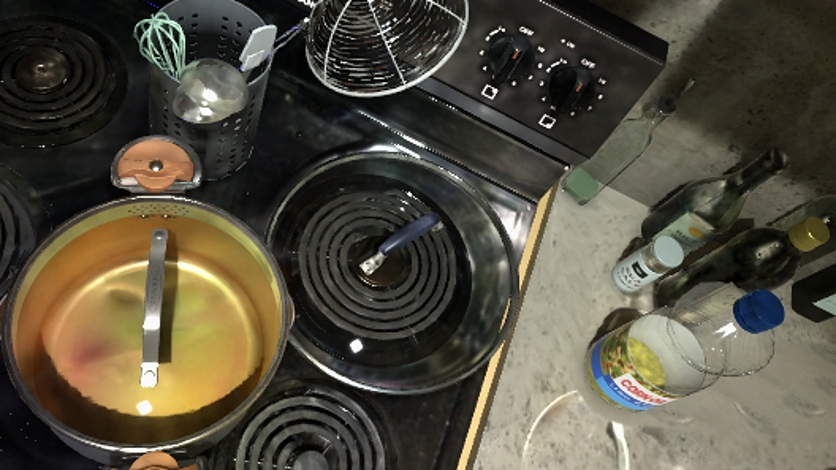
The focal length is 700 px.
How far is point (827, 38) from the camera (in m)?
0.741
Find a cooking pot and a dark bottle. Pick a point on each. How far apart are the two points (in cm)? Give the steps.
Cooking pot: pixel (141, 165), depth ~ 64.3 cm
Dark bottle: pixel (705, 209), depth ~ 91.2 cm
Offset across the image ~ 63.2 cm
Depth offset = 91.2 - 64.3 = 26.9 cm
Total distance = sqrt(offset across the image**2 + depth offset**2) = sqrt(63.2**2 + 26.9**2) = 68.7 cm
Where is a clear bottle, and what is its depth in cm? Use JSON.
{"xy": [729, 337], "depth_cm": 69.3}
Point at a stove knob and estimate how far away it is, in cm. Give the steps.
Position in the image: (580, 79)
Edge pixels: (551, 96), (595, 78)
Apparent size = sqrt((595 - 551)**2 + (96 - 78)**2) = 48 px
Physical size ~ 4.9 cm
Distance = focal length * physical size / apparent size = 700 * 4.9 / 48 = 71.5 cm
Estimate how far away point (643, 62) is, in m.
0.717
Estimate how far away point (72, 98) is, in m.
0.809
